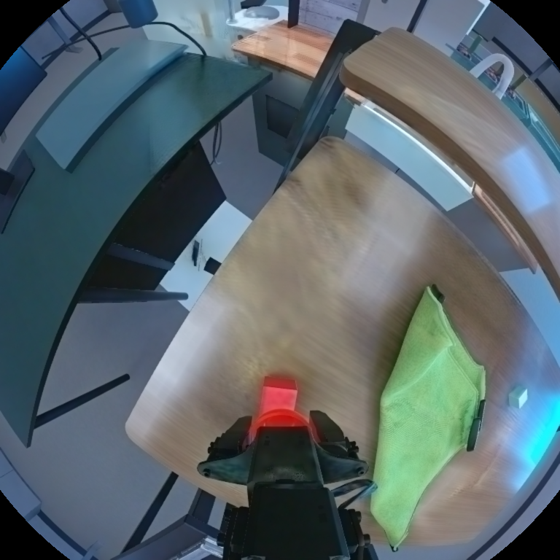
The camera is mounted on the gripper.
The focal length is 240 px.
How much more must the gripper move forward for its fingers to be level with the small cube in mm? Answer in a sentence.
The gripper's remaining advance to be level with the small cube is 24 millimeters.
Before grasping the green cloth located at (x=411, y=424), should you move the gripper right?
Yes
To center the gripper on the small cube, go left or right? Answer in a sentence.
To bring the tool in line with the small cube, nudge it right.
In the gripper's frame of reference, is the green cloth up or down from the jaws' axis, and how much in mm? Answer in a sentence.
The up/down offset of the green cloth from the tool axis, in the tool frame, is 36 millimeters down.
